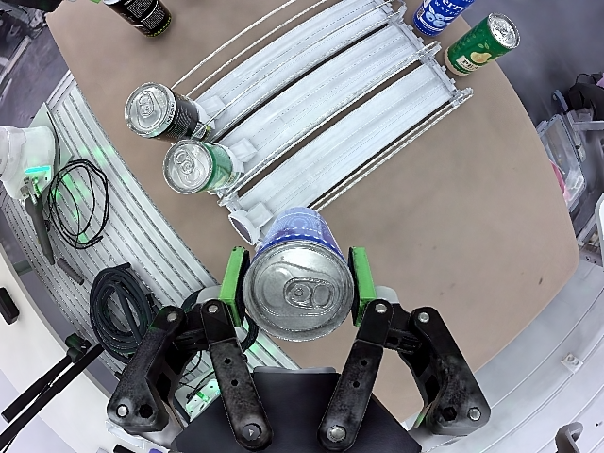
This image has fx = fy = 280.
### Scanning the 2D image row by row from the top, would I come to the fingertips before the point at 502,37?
No.

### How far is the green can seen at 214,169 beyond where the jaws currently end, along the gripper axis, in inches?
That'd be 4.6in.

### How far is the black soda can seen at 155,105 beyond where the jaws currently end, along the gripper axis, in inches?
That'd be 5.4in.

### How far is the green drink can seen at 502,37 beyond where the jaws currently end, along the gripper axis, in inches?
That'd be 7.7in.

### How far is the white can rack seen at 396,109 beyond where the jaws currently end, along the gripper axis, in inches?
That'd be 10.5in.

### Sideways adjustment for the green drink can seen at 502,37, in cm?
It's 24.2cm to the right.

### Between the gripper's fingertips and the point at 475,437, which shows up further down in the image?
The point at 475,437 is further down in the image.

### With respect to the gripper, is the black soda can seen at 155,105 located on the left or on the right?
From what I can see, left.

